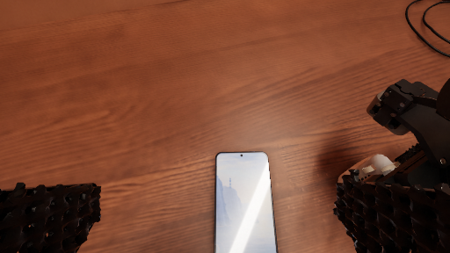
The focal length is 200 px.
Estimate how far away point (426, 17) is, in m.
0.435
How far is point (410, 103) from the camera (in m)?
0.162
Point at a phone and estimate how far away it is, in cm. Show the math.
Location: (244, 197)
Edge pixels: (214, 202), (273, 202)
Apparent size = 273 - 214 = 59 px
True size ≈ 7.6 cm
Distance from the camera = focal length * true size / apparent size = 200 * 7.6 / 59 = 25.8 cm
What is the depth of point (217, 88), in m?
0.354
